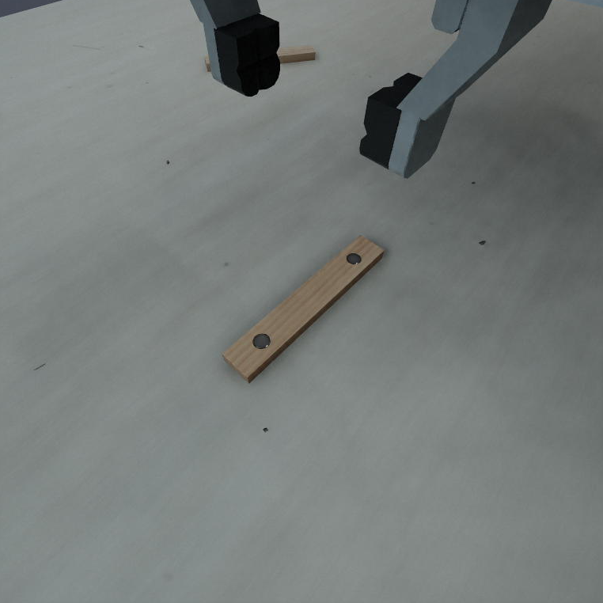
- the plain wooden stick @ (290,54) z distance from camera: 35.9 centimeters
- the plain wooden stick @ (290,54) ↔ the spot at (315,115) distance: 10.1 centimeters
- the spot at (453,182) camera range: 26.0 centimeters
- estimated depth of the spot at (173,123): 29.8 centimeters
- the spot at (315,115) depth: 30.8 centimeters
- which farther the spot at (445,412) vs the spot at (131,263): the spot at (131,263)
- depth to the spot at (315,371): 17.6 centimeters
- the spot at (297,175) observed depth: 26.2 centimeters
